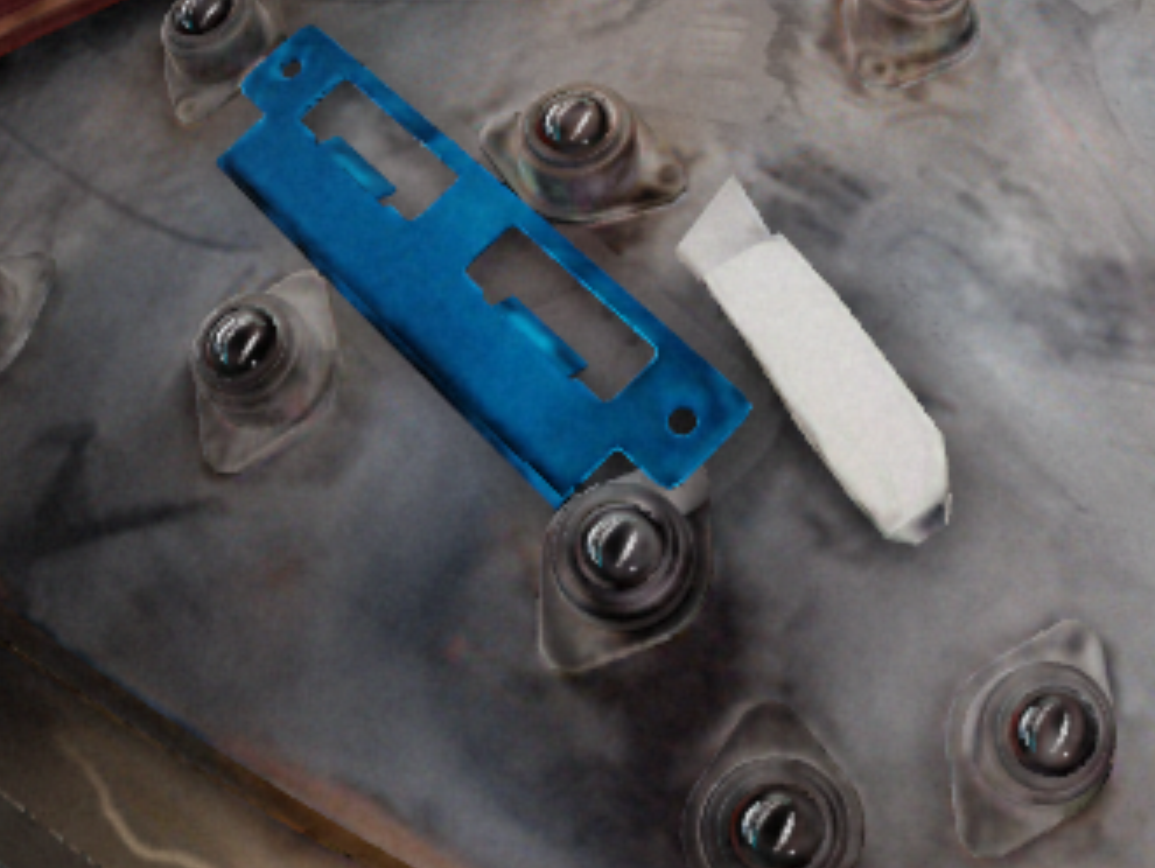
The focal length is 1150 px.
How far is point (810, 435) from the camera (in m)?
0.210
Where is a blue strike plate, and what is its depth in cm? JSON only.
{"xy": [537, 393], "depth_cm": 21.9}
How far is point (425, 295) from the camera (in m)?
0.228
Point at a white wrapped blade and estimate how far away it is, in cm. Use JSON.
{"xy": [750, 278], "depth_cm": 22.4}
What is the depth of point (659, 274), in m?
0.230
